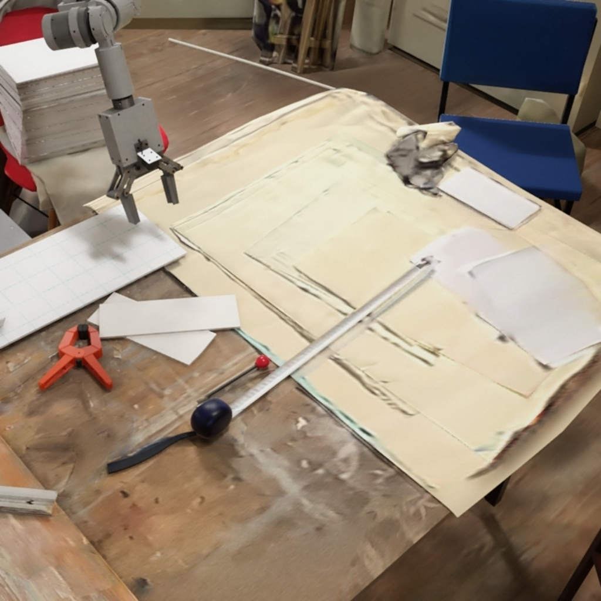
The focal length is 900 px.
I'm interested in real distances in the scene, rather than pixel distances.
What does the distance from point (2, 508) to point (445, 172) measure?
3.810 feet

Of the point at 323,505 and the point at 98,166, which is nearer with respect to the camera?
the point at 323,505

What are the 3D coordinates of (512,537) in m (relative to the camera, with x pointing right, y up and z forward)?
(0.504, -0.564, 2.136)

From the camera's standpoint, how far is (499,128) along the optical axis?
2604mm

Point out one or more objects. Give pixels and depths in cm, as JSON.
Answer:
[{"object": "white strip", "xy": [200, 314], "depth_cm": 161.9}, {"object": "crumpled grey cloth", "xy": [418, 161], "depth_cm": 196.9}, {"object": "white paper sheet", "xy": [519, 279], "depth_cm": 172.8}, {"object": "white rectangular slab", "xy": [510, 209], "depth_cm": 188.0}, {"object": "dark blue tape measure", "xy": [217, 418], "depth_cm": 140.0}]

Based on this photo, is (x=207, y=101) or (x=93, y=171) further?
(x=207, y=101)

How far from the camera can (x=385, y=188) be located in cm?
191.4

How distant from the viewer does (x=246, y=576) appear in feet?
4.172

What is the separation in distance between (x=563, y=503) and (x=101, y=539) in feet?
4.331

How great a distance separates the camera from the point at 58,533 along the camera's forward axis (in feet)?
4.230

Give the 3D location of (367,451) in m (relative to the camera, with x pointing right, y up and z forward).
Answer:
(0.107, -0.242, 1.439)

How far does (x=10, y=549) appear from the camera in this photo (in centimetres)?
126.7

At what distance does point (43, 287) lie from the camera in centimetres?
163.5

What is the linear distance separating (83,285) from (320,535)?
25.70 inches

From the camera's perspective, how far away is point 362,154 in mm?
1997

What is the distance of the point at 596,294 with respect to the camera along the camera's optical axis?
1.717 metres

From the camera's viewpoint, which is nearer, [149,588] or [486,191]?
[149,588]

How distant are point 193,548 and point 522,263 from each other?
865 mm
